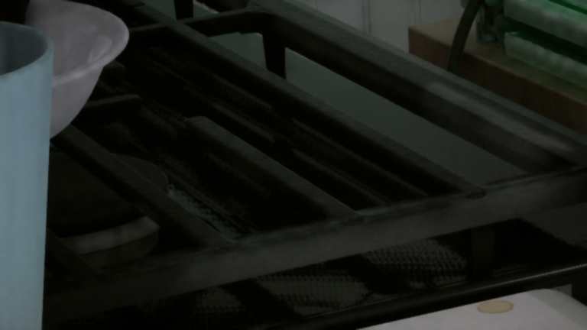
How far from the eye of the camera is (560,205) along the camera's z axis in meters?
0.831

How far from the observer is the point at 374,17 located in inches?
67.73

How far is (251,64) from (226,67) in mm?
17

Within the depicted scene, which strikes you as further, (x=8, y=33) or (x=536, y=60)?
(x=536, y=60)

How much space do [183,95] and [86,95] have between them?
0.329m

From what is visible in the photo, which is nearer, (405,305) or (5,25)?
(5,25)

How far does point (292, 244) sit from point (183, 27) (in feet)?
0.980

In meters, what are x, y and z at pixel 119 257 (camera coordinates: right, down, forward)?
(-0.073, 0.039, 0.932)

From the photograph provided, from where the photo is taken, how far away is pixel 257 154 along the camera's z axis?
2.860 feet

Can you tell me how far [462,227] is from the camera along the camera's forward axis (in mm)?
815

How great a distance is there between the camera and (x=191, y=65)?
113.9 centimetres

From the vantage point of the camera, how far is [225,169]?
40.29 inches

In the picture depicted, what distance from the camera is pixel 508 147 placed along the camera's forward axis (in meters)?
0.881

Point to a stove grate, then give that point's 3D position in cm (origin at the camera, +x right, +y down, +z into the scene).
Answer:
(291,246), at (-0.1, 2.9, 78.5)

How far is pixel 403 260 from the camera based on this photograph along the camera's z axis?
85.0 centimetres

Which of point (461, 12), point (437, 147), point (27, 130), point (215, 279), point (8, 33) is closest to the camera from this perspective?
point (27, 130)

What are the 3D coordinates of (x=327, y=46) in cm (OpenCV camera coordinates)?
(1.6, -5.4, 102.6)

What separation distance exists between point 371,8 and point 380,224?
930mm
